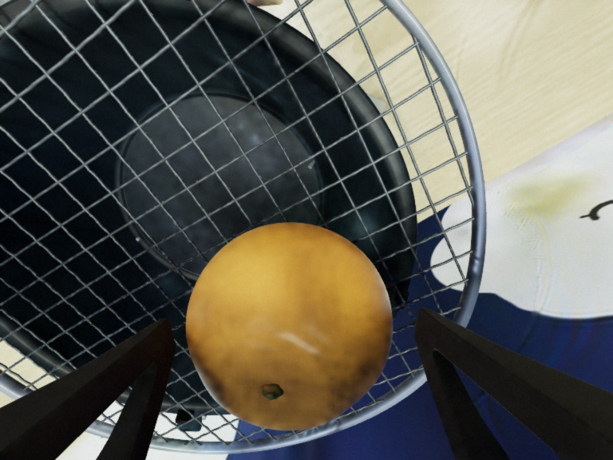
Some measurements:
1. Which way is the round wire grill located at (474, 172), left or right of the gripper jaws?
Right
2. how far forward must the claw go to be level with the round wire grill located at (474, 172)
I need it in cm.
Roughly 2.3 cm
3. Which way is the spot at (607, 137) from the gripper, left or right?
Right
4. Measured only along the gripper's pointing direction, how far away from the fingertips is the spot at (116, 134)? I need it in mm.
Roughly 130 mm
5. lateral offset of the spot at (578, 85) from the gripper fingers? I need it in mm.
Right 260 mm
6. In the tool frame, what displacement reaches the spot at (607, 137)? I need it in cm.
Right 29.1 cm; up 3.6 cm; forward 19.1 cm
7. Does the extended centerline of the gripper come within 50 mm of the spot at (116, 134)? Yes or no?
No
